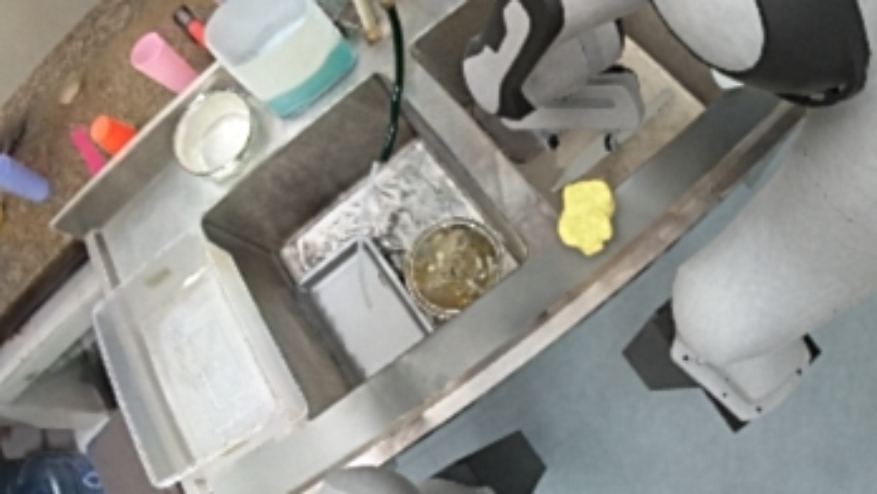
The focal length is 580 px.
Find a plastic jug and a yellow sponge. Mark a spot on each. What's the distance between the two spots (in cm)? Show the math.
Plastic jug: at (245, 36), depth ≈ 99.8 cm
Yellow sponge: at (580, 223), depth ≈ 78.6 cm
Difference across the image ≈ 62.7 cm
Depth difference = 99.8 - 78.6 = 21.2 cm
Straight-line distance = sqrt(difference across the image^2 + depth difference^2) = sqrt(62.7^2 + 21.2^2) = 66.2 cm
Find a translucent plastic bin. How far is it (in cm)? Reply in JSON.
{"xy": [230, 409], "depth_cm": 93.8}
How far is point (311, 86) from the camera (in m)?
1.021
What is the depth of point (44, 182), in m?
1.219
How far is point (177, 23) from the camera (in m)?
1.185
